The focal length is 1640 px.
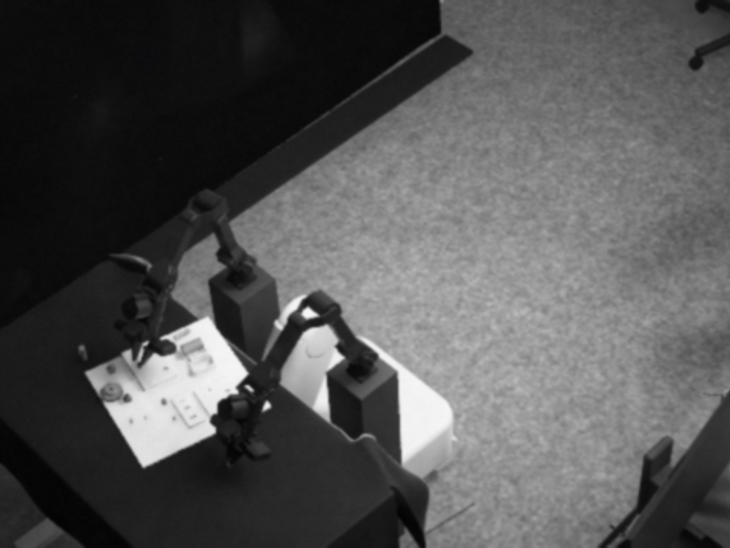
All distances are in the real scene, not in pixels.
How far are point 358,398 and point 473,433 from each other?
97.6 centimetres

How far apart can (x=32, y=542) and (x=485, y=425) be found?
4.885 ft

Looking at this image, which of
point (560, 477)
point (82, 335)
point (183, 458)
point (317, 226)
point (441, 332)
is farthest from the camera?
point (317, 226)

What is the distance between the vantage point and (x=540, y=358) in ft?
18.110

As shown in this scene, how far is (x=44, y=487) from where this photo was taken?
14.515ft

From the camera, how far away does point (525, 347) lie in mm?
5555

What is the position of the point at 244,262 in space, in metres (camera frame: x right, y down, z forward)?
(-0.342, -0.032, 4.629)

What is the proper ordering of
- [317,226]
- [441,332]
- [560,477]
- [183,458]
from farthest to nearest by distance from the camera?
[317,226] > [441,332] > [560,477] > [183,458]

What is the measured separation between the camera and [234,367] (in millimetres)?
4512

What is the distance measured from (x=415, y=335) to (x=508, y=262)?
47.1cm

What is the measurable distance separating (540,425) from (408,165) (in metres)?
1.314

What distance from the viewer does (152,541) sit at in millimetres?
4142

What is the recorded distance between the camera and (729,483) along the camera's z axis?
161.16 inches

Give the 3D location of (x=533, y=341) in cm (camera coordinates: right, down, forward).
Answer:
(57.1, 23.0, 557.1)

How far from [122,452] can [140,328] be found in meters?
0.338

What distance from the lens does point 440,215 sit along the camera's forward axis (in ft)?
19.692

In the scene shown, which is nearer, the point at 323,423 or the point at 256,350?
the point at 323,423

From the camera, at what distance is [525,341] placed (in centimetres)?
557.3

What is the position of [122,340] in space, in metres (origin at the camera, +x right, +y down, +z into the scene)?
(-0.684, 0.186, 4.606)

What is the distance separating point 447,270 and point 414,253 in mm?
146

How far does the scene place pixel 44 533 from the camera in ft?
16.680

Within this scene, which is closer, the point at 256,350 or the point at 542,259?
the point at 256,350
